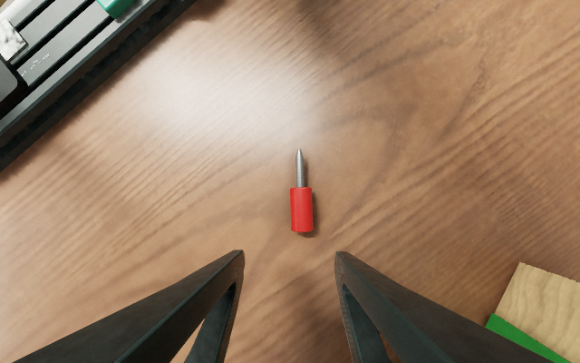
Input: what's the side-to-side gap from the fingers to the pin near (x=301, y=195)
Output: 0.8 cm right.
Input: what's the side-to-side gap from the fingers to the point at (x=298, y=170)
Output: 0.7 cm right.
Input: what's the side-to-side gap from the fingers to the point at (x=166, y=90)
[A] 9.6 cm left
[B] 9.6 cm right
Output: A
Input: what's the side-to-side gap from the fingers to the point at (x=267, y=231)
Output: 1.6 cm left.
